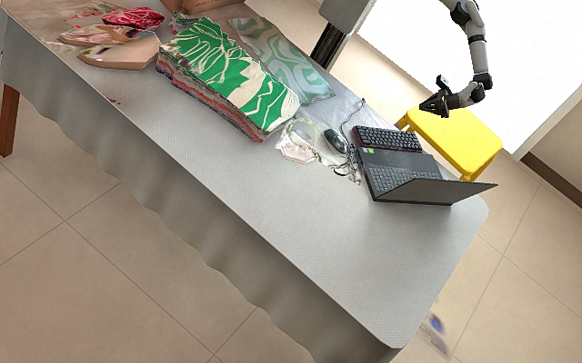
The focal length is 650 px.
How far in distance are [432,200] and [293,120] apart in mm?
602

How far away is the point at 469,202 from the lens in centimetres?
256.7

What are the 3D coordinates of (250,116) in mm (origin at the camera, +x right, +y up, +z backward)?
(-140, 226, -2249)

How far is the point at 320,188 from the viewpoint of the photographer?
7.505ft

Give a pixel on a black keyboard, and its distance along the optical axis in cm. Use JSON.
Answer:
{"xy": [386, 141], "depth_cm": 254.1}

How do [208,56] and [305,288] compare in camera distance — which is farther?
[208,56]

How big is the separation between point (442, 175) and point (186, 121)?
105.3 cm

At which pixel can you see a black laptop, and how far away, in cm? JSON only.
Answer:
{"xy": [391, 179], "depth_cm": 243.6}

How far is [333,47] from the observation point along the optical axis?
2910 millimetres

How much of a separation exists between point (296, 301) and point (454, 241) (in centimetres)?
67.2

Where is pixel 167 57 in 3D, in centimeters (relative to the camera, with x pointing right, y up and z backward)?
(-43.1, 43.4, -226.9)

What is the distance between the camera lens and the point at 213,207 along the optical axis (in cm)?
211.9

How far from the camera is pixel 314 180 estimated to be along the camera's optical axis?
2.300 meters

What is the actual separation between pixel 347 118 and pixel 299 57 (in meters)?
0.345

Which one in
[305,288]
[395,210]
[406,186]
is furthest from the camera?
[395,210]

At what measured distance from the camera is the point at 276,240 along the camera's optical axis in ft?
6.772

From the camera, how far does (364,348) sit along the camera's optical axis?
6.703 feet

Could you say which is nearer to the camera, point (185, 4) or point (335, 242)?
point (335, 242)

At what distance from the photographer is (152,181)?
2216 millimetres
